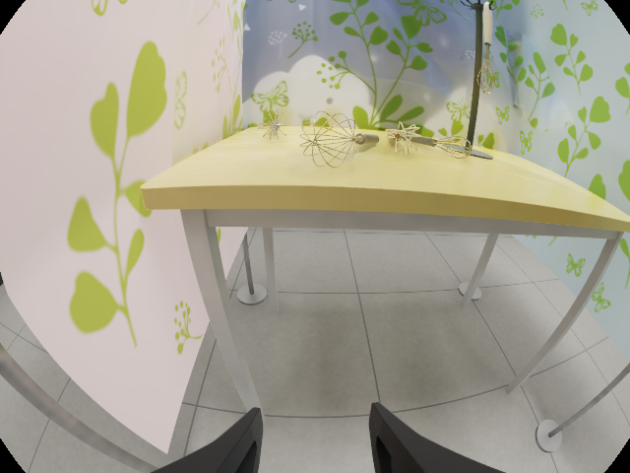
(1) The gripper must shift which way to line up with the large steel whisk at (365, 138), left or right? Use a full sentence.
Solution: Aligning the TCP with the large steel whisk at (365, 138) requires a shift to the right.
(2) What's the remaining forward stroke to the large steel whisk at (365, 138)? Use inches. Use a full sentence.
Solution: Counting only the direction the gripper points, the large steel whisk at (365, 138) is ahead of the jaw tips by 12.6 in.
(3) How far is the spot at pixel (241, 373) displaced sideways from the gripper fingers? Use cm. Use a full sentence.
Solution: The TCP must translate sideways to align with the spot at pixel (241, 373), by 14.6 cm left.
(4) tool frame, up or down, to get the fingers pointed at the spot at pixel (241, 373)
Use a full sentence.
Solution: In gripper coordinates, pointing straight at the spot at pixel (241, 373) requires the gripper to move down.
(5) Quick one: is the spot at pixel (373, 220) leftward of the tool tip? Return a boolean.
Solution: false
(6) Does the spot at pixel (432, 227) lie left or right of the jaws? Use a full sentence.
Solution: Compared with the jaws, the spot at pixel (432, 227) is off to the right.
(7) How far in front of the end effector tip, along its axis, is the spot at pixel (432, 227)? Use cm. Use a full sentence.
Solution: The spot at pixel (432, 227) lies ahead of the gripper tips, along the gripper axis, by 21.9 cm.
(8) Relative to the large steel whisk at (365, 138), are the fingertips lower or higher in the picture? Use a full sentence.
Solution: In the picture, the fingertips appear lower than the large steel whisk at (365, 138).
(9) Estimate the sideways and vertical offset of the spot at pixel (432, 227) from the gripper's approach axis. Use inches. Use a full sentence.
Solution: The alignment correction needed for the spot at pixel (432, 227) in the gripper's frame is 5.8 in right and 2.4 in up.
